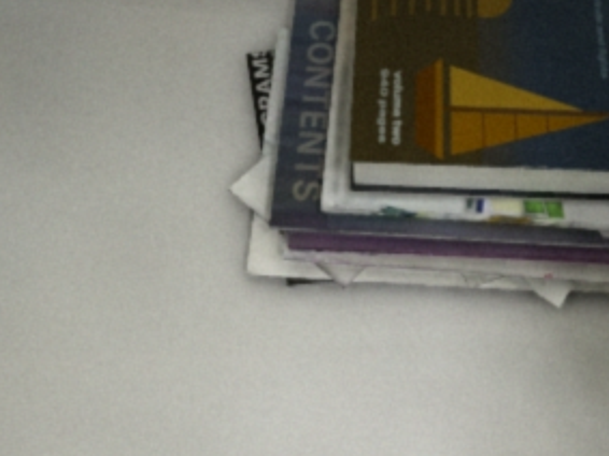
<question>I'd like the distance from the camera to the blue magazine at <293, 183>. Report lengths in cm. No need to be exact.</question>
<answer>65</answer>
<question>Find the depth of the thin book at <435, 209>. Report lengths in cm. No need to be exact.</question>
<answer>62</answer>
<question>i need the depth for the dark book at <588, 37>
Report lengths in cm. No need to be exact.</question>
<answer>64</answer>
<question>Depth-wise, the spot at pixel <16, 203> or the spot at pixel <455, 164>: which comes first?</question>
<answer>spot at pixel <455, 164></answer>
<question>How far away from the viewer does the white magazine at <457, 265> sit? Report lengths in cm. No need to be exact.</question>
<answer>63</answer>
